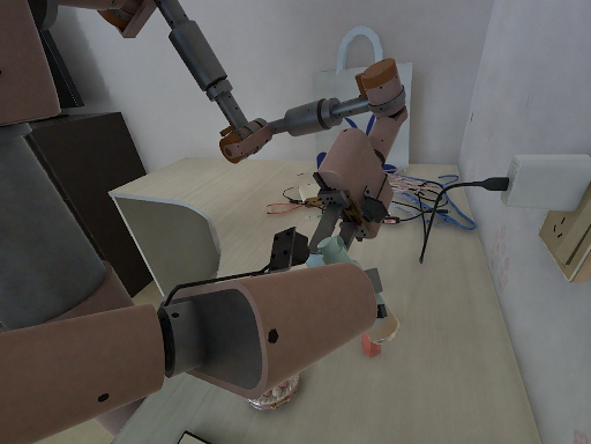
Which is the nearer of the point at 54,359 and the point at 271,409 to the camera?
the point at 54,359

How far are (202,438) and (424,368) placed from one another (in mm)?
289

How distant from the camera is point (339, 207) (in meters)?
0.331

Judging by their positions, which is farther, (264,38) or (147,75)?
(147,75)

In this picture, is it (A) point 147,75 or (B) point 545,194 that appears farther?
(A) point 147,75

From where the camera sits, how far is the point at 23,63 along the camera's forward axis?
1.073 feet

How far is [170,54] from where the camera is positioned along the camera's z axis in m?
1.143

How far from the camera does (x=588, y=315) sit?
0.232m

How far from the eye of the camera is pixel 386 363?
1.177 ft

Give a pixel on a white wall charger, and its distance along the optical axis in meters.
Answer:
[566, 180], 0.238 meters

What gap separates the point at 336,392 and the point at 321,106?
0.467 meters

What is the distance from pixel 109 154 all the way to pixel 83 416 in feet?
5.356

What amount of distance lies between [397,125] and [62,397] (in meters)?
0.470

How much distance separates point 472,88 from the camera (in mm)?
811

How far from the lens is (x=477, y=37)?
2.459 feet

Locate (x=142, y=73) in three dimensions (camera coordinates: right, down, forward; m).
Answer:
(-0.738, -0.716, 1.248)

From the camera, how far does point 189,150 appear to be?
4.543ft

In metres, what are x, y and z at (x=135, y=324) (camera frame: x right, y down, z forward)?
(-0.074, 0.047, 0.119)
